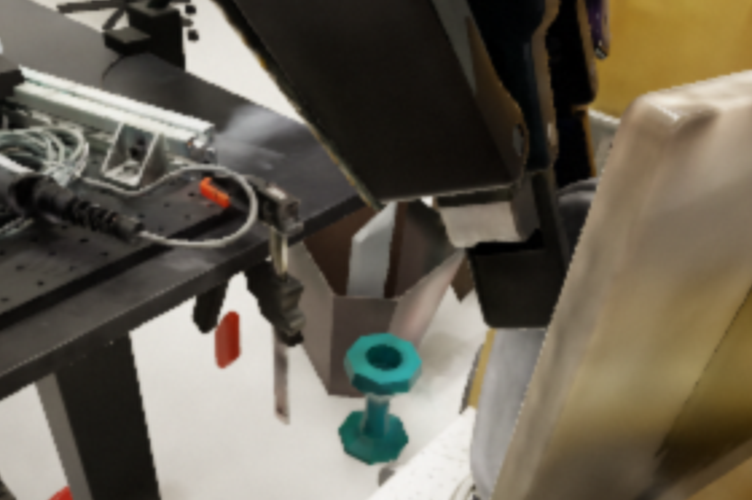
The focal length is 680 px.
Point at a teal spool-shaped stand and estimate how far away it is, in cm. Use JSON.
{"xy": [380, 434], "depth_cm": 126.8}
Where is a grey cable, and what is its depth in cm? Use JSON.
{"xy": [12, 141], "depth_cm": 56.1}
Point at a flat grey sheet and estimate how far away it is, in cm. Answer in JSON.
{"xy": [363, 251], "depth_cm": 117.4}
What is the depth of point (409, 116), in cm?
10.4
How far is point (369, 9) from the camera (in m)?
0.089
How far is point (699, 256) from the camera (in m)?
0.122
